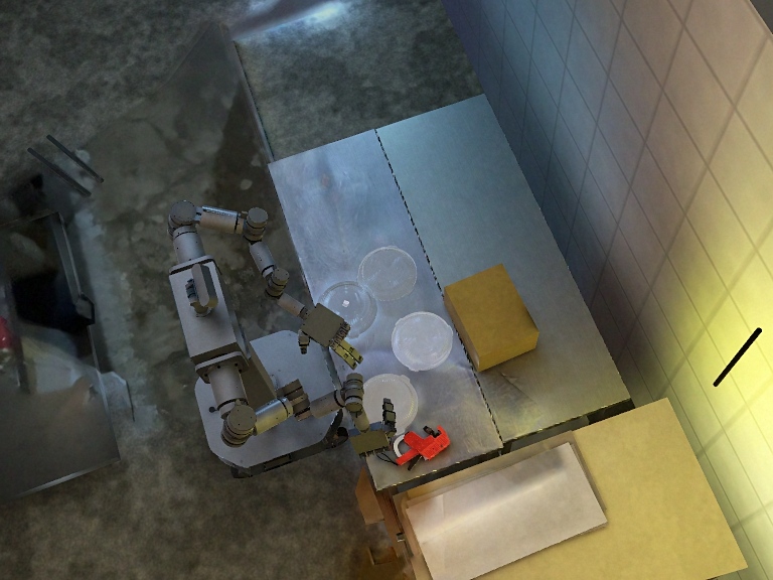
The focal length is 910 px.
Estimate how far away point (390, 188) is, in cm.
397.6
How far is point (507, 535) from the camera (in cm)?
335.0
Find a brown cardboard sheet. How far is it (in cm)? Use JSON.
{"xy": [471, 471], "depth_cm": 346.5}
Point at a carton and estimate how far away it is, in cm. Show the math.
Location: (490, 342)
Opposite edges: (470, 276), (511, 358)
Size in pixels = √((511 − 470)² + (358 − 276)²) = 92 px
Real size ≈ 36.2 cm
Depth = focal length × real size ÷ size in pixels = 910 × 36.2 ÷ 92 = 358.1 cm
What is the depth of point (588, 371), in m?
3.58
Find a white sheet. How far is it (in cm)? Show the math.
Location: (472, 513)
Opposite edges: (421, 551), (588, 482)
Size in pixels = √((588 − 421)² + (551 − 482)²) = 181 px
Real size ≈ 67.0 cm
Depth = focal length × real size ÷ size in pixels = 910 × 67.0 ÷ 181 = 336.9 cm
